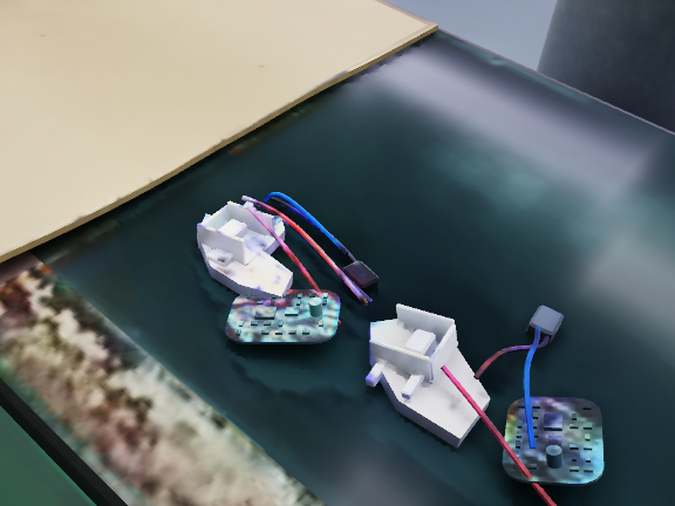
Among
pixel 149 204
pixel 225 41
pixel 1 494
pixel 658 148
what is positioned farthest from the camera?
pixel 225 41

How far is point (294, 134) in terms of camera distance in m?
0.472

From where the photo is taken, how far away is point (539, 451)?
315 mm

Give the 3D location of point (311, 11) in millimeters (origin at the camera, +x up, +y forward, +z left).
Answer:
(172, 567, 19)

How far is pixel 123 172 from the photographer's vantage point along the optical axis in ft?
1.382

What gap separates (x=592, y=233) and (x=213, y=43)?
0.882 feet

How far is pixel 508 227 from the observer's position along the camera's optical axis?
42.6 centimetres

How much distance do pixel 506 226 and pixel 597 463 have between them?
0.505ft

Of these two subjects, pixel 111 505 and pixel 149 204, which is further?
pixel 149 204

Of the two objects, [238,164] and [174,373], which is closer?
[174,373]

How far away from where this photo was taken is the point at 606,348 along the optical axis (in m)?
0.371

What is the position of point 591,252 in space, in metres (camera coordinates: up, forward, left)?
(0.000, 0.418, -0.131)

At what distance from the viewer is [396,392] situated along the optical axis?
0.334 metres

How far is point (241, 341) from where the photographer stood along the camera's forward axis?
34.6 cm

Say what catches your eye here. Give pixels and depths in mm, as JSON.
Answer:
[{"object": "circuit board assemblies", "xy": [429, 355], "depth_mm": 346}, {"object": "assembly", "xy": [260, 312], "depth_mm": 359}]

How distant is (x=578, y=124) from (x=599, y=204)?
0.077 metres

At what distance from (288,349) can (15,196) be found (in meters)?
0.164

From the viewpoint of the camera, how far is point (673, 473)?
0.326 m
